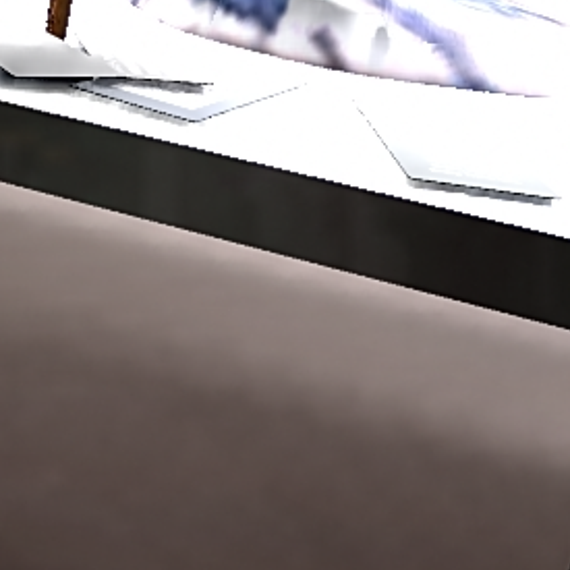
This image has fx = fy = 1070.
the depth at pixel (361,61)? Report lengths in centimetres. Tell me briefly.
Pixel (361,61) is at a depth of 56.0 cm.
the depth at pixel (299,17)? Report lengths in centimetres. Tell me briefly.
Pixel (299,17) is at a depth of 56.2 cm.
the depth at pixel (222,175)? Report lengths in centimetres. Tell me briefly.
Pixel (222,175) is at a depth of 38.2 cm.
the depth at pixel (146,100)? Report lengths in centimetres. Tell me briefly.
Pixel (146,100) is at a depth of 41.9 cm.
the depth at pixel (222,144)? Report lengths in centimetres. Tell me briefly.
Pixel (222,144) is at a depth of 39.1 cm.
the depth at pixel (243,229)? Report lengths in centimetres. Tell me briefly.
Pixel (243,229) is at a depth of 38.8 cm.
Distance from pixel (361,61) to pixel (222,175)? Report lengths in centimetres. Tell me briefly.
Pixel (222,175) and pixel (361,61) are 20.4 cm apart.
